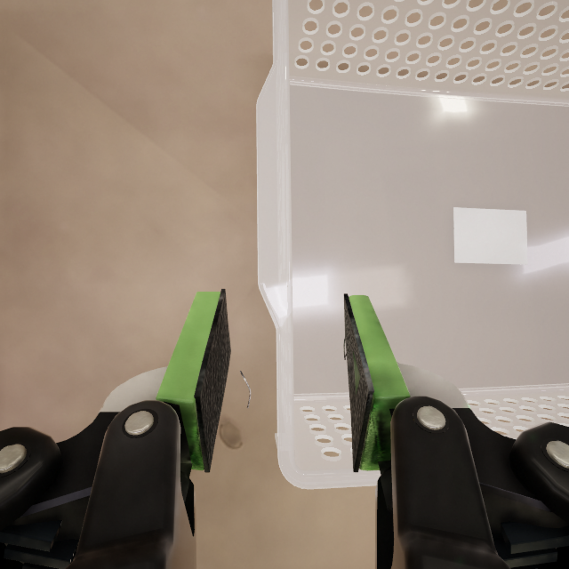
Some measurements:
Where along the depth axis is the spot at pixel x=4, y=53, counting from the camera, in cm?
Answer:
19.6
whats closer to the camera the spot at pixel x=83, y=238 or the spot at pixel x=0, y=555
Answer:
spot at pixel x=0, y=555
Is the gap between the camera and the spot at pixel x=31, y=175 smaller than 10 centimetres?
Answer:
No.
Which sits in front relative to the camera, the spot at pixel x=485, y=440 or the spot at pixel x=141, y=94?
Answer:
spot at pixel x=485, y=440
